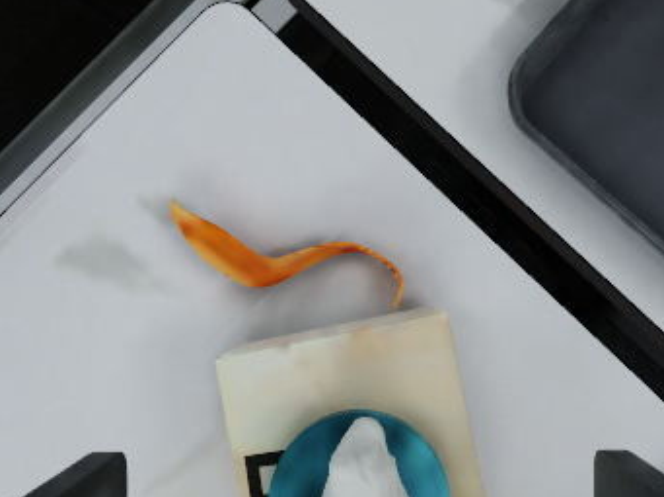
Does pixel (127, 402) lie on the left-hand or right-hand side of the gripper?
left
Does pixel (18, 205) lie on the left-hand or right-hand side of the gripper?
left
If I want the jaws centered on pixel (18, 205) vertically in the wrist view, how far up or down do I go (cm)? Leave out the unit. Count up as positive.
+7.8
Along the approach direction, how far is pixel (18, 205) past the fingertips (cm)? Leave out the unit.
19.9
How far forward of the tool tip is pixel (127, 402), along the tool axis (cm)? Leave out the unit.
19.9
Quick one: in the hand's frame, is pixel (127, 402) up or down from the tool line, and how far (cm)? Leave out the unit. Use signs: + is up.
-2.1
